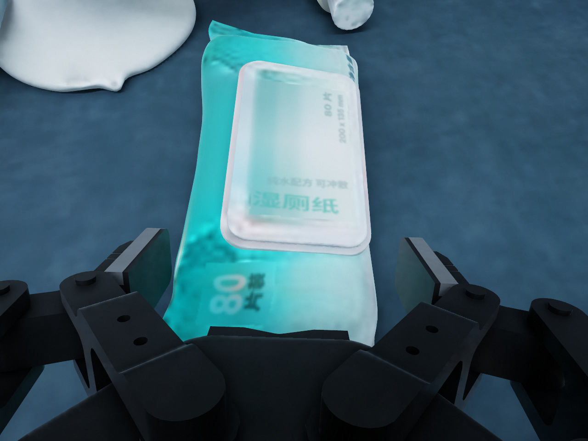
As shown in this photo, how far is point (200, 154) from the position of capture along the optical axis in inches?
7.24

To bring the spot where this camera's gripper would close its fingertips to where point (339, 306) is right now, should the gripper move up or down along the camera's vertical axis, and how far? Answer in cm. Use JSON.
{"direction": "down", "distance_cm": 2.2}

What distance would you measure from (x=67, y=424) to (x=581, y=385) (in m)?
0.092

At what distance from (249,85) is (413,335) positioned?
0.496ft

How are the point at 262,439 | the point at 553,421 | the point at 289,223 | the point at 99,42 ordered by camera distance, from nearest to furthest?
1. the point at 262,439
2. the point at 553,421
3. the point at 289,223
4. the point at 99,42

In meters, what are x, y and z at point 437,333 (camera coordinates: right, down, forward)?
(0.028, 0.022, 0.078)

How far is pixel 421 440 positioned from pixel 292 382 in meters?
0.023

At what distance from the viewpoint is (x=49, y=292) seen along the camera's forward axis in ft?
0.347

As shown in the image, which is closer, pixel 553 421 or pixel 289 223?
pixel 553 421

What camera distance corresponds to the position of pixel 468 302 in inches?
3.92

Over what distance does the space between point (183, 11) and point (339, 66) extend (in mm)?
137

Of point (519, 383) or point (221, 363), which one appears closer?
point (221, 363)

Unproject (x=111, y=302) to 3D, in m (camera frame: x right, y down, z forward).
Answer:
(-0.039, 0.017, 0.085)

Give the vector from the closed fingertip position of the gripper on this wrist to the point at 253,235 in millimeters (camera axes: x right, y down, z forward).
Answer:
(-12, -6, 1)

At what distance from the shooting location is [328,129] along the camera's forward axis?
187 millimetres

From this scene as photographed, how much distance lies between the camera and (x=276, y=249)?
15.7 cm

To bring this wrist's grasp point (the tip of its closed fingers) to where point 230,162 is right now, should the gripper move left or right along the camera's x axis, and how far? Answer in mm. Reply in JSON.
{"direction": "left", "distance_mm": 24}

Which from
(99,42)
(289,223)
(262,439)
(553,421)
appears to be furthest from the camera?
(99,42)

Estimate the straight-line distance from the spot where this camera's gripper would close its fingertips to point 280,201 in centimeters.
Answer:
2.2

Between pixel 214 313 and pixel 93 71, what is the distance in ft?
0.610

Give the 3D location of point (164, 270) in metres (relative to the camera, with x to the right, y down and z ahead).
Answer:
(-0.046, 0.018, 0.142)

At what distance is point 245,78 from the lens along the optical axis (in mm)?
194

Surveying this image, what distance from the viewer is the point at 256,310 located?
0.154m

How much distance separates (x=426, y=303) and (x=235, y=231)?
0.085 meters

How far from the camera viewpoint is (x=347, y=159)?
0.592 ft

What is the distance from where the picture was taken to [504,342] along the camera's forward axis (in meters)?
0.099

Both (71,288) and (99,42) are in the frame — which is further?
(99,42)
